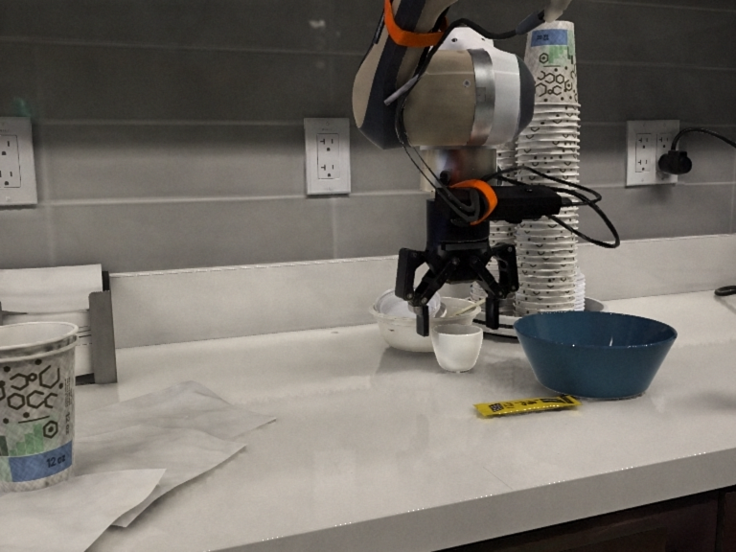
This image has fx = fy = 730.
**Question:** i need the depth for the paper napkin at (203,416)
**Answer:** 73.8 cm

**Question:** What's the camera depth reading for the black power cable at (677,162)?
**Answer:** 128.6 cm

**Question:** For this image, is the camera closer to the paper cup at (59,333) or not, when compared with the white small cup at (460,356)? (yes/no)
**Answer:** yes

**Question:** The blue bowl at (607,347) vs pixel (505,346): is the first one nearer the camera? (yes/no)
**Answer:** yes

